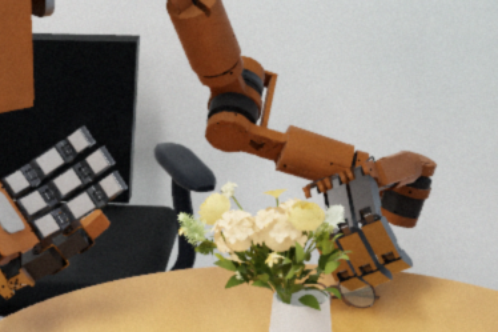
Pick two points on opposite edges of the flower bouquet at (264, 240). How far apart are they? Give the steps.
True span: about 20.3 cm
Opposite edges: (179, 220), (339, 258)
Span in the image = sqrt((339 - 179)^2 + (258 - 220)^2) = 164 px
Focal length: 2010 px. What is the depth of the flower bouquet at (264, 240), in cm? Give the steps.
Depth = focal length * true span / span in the image = 2010 * 20.3 / 164 = 248.8 cm
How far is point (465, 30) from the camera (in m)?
4.098
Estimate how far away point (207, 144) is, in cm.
427.3
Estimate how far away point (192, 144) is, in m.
4.278
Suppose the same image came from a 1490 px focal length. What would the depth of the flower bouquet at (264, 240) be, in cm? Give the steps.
Depth = focal length * true span / span in the image = 1490 * 20.3 / 164 = 184.4 cm
